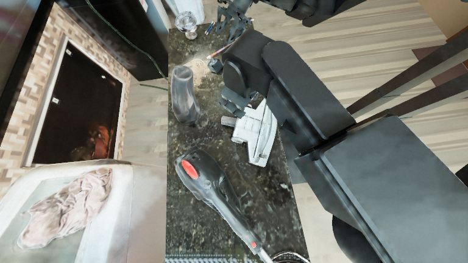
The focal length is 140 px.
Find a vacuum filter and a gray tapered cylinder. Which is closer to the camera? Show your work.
Vacuum filter: pixel (181, 22), depth ≈ 57.2 cm
Gray tapered cylinder: pixel (182, 109), depth ≈ 42.8 cm
Depths: 42.8 < 57.2
Answer: gray tapered cylinder
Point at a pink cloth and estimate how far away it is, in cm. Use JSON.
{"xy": [72, 211], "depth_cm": 53.2}
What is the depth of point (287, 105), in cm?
18.3
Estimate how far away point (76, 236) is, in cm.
52.5
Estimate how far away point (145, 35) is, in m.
1.263
